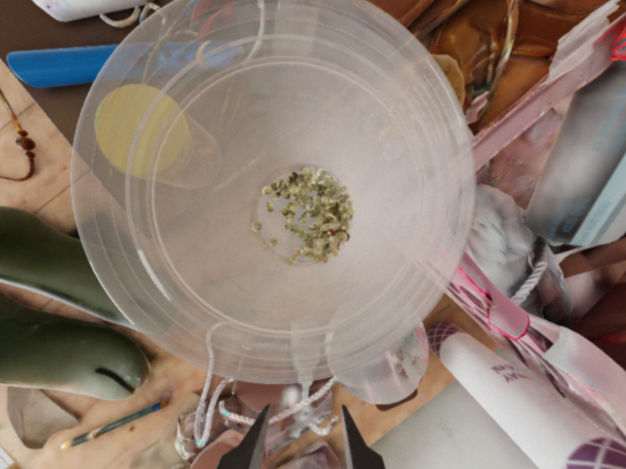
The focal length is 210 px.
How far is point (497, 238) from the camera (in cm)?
16.4
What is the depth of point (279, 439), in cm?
26.2
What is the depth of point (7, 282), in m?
0.185
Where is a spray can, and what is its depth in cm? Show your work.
Position in the image: (547, 420)
Opposite edges: (524, 451), (560, 400)
Span in the image = sqrt((560 - 524)**2 + (451 - 400)**2) = 62 px
Real span ~ 4.4 cm
Distance = focal length * real span / span in the image = 210 * 4.4 / 62 = 14.9 cm
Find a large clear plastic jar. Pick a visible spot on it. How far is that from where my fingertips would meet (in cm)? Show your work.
Where the fingertips would meet: pixel (306, 408), depth ~ 12.1 cm
Large clear plastic jar: pixel (137, 151), depth ~ 7.2 cm
Forward = object depth - fingertip depth = 7.2 - 12.1 = -4.9 cm
Right of the fingertips ~ -5.7 cm
Down from the fingertips ~ -13.1 cm
Straight-line distance = sqrt(forward**2 + right**2 + down**2) = sqrt((-4.9)**2 + (-5.7)**2 + (-13.1)**2) = 15.1 cm
